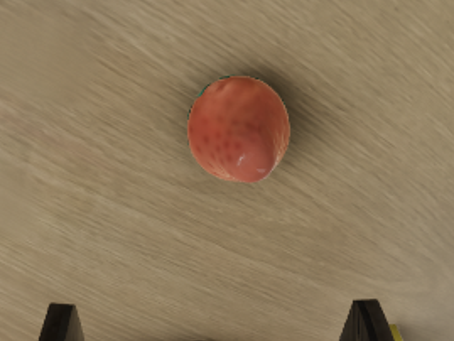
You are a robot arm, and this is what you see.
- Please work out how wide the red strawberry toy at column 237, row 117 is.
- 0.042 meters
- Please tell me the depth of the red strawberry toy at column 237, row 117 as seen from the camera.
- 0.165 meters
